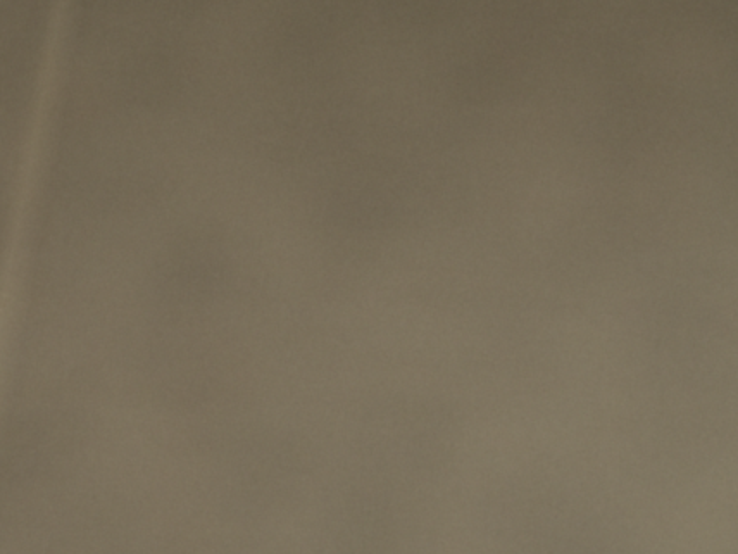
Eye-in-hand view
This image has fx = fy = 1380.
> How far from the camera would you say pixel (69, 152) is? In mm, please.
around 556mm
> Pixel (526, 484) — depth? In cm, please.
around 50.4cm
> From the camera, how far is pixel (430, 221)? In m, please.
around 0.543m
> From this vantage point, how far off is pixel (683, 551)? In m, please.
around 0.495m
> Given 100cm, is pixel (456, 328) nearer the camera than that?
yes
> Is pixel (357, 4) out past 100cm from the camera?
no
